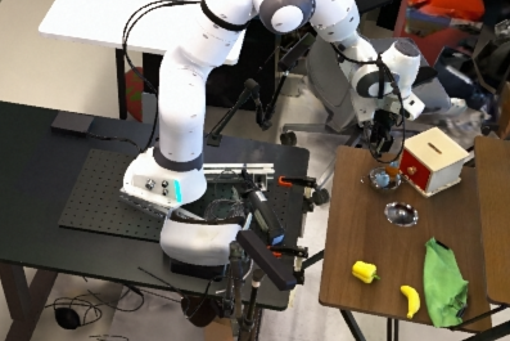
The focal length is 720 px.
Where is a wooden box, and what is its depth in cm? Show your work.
Pixel: (427, 169)
Edges: (412, 185), (450, 139)
Span in pixels = √((450 − 412)² + (185 − 139)²) = 60 px
Real span ≈ 18.2 cm
Distance from the camera = focal length × real span / span in pixels = 720 × 18.2 / 60 = 218.4 cm
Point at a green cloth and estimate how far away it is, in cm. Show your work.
Pixel: (447, 285)
Edges: (423, 282), (468, 282)
Span in pixels = 468 − 423 = 45 px
Real span ≈ 11.6 cm
Distance from the camera = focal length × real span / span in pixels = 720 × 11.6 / 45 = 185.6 cm
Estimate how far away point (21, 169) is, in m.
2.072
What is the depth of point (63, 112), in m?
2.215
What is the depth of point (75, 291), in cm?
269.8
